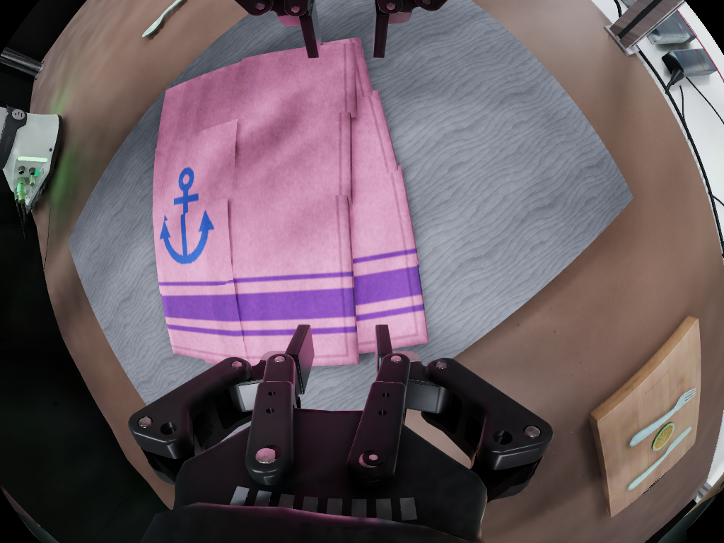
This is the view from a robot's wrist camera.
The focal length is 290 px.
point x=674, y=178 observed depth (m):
0.224
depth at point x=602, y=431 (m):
0.247
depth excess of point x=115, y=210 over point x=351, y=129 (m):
0.043
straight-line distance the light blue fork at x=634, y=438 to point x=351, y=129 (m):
0.524
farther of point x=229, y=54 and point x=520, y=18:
point x=520, y=18
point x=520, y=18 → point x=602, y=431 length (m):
0.549
